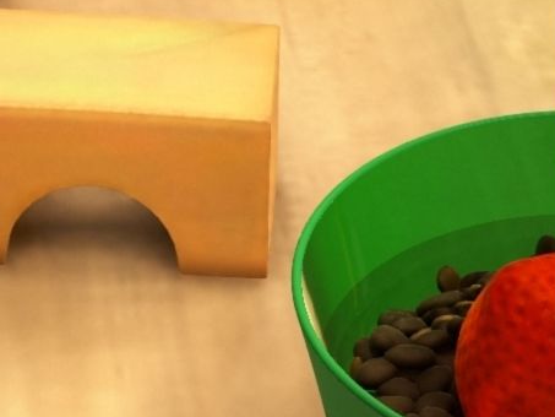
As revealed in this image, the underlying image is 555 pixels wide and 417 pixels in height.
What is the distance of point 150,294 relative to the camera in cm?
76.7

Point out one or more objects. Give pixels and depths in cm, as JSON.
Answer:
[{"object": "tan block", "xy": [136, 118], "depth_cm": 75.2}]

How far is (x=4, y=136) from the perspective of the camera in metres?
0.756

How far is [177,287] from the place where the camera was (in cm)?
76.9

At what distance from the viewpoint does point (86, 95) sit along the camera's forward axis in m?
0.756

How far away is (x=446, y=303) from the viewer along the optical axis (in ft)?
2.392

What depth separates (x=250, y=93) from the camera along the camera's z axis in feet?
2.488

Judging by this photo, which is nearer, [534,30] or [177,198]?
[177,198]

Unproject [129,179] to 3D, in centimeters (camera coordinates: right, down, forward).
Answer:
(-3.0, -0.6, 76.1)

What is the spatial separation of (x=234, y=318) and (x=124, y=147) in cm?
4.1

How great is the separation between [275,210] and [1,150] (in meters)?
0.067

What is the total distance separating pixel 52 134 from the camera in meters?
0.755

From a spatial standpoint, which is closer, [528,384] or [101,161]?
[528,384]

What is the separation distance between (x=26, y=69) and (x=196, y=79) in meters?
0.035

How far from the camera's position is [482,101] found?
0.831 meters

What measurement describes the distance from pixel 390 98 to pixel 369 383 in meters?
0.137

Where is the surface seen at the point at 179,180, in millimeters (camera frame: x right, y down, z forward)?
(-20, -6, 760)

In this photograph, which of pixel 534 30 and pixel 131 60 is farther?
pixel 534 30
